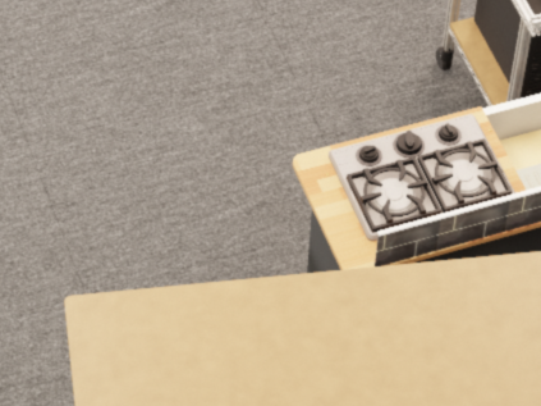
<question>Hey, which is nearer the camera, the spot at (244, 386) or the spot at (31, 51)?
a. the spot at (31, 51) b. the spot at (244, 386)</question>
<answer>b. the spot at (244, 386)</answer>
<question>What is the distance between the camera and the spot at (400, 53)?
a. 64 feet b. 32 feet c. 17 feet d. 8 feet</question>
<answer>c. 17 feet</answer>
<question>Does the camera see the spot at (422, 8) at a greater distance than the spot at (329, 316)?
a. Yes b. No</question>
<answer>a. Yes</answer>
<question>Looking at this photo, what's the depth of the spot at (234, 113)?
a. 9 feet b. 16 feet c. 5 feet</question>
<answer>b. 16 feet</answer>
<question>depth of the spot at (308, 76)
a. 3 feet b. 16 feet c. 7 feet</question>
<answer>b. 16 feet</answer>
<question>Estimate the distance that separates the spot at (31, 51) and the spot at (308, 76).
a. 1 foot b. 2 feet</question>
<answer>b. 2 feet</answer>
